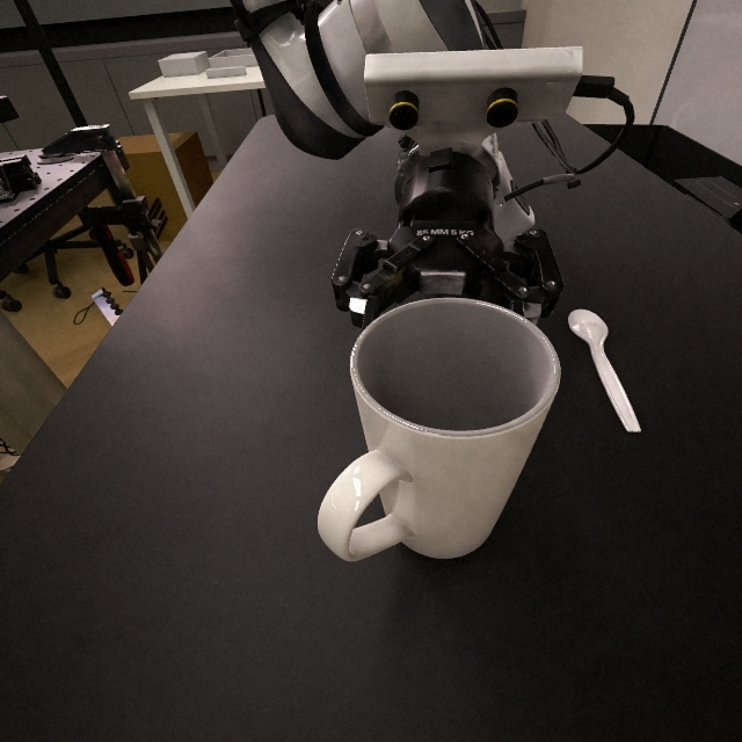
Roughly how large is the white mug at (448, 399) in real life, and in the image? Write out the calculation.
True size ≈ 13.9 cm
Opposite edges: (417, 552), (469, 299)
Size in pixels = √((469 − 417)² + (552 − 299)²) = 258 px
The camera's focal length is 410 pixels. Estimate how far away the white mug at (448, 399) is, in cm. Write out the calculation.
Distance from the camera = focal length × true size ÷ size in pixels = 410 × 13.9 ÷ 258 = 22.1 cm
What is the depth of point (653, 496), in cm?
25.3
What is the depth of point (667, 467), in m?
0.267
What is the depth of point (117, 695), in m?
0.201
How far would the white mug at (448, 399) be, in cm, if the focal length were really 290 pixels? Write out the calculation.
Distance from the camera = focal length × true size ÷ size in pixels = 290 × 13.9 ÷ 258 = 15.6 cm
